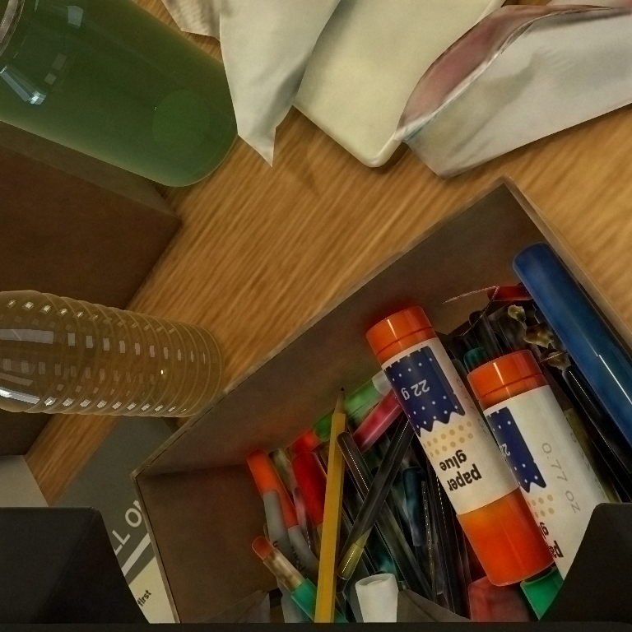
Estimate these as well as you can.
From where the picture was taken, the blue marker at (609,360) is about 215 mm away.
The yellow pencil at (327,595) has a depth from the camera of 253 mm.
Between the crumpled white packaging at (567,71) and the white crumpled sheet at (277,58), the lens is nearest to the crumpled white packaging.
In this image, the depth of the glue stick at (519,434) is roughly 218 mm.
The camera sees pixel (305,138) at a depth of 385 mm.
Relative to the camera, pixel (607,243) is deeper than pixel (595,499) by 76 mm.
Seen from the camera, pixel (615,133) lies at a depth of 291 mm.
